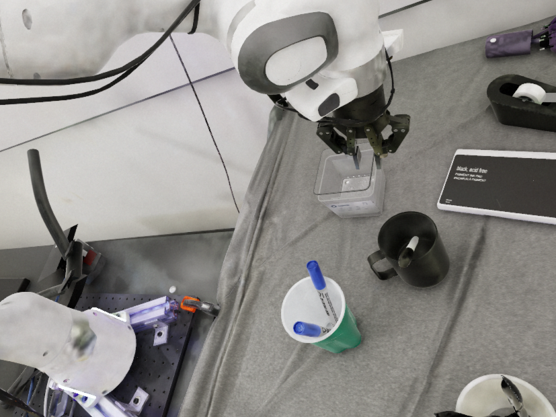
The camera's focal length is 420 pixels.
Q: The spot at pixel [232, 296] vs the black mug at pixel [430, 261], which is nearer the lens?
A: black mug at pixel [430, 261]
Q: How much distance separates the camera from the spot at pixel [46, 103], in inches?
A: 52.3
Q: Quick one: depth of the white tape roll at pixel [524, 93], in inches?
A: 26.5
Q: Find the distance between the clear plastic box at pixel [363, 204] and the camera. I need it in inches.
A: 28.3
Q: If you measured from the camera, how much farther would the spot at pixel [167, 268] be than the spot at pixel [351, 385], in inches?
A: 13.4
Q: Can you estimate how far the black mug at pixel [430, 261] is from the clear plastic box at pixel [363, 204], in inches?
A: 6.8
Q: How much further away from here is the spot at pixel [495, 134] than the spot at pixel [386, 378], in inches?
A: 5.0
